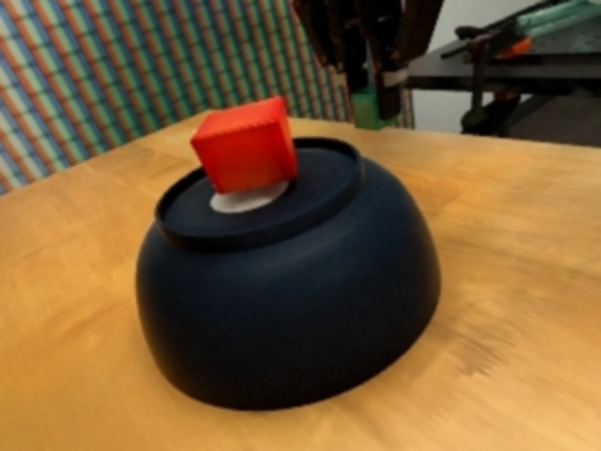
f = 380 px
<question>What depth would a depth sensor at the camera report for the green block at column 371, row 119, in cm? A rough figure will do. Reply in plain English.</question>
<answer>I'd estimate 31 centimeters.</answer>
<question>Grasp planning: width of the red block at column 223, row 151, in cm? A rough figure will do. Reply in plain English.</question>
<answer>Probably around 4 centimeters.</answer>
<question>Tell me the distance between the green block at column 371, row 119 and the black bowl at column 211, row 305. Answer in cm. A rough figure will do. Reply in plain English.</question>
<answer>Approximately 23 centimeters.</answer>
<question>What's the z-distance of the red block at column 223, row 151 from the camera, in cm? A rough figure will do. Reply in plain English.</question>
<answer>About 16 centimeters from the camera.</answer>
